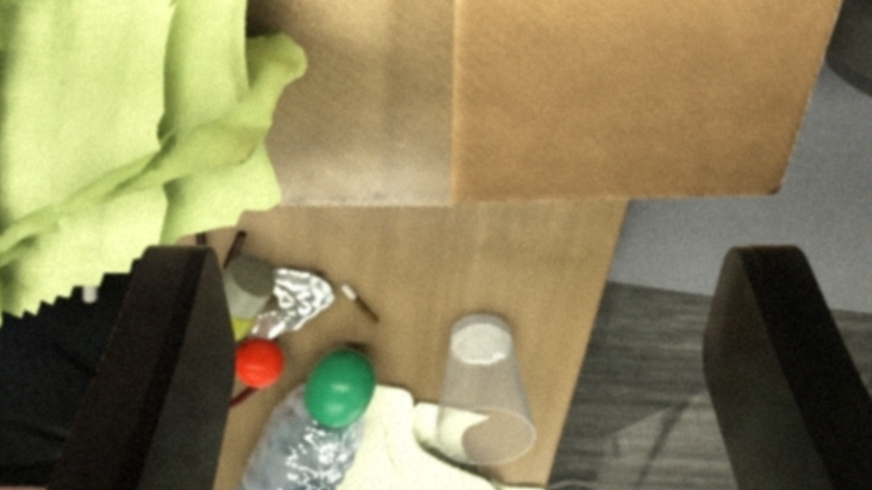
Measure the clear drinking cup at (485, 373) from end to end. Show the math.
Real span ≈ 12.6 cm
Endpoints: (485, 314), (485, 463)
Apparent span = 463 − 314 = 149 px
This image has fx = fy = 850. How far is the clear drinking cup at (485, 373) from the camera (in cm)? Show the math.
Distance = focal length × real span ÷ apparent span = 850 × 12.6 ÷ 149 = 71.9 cm
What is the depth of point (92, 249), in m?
0.216
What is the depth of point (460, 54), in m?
0.288
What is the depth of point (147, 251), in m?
0.094
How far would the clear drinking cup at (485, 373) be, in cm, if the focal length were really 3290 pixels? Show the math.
Distance = focal length × real span ÷ apparent span = 3290 × 12.6 ÷ 149 = 278.2 cm
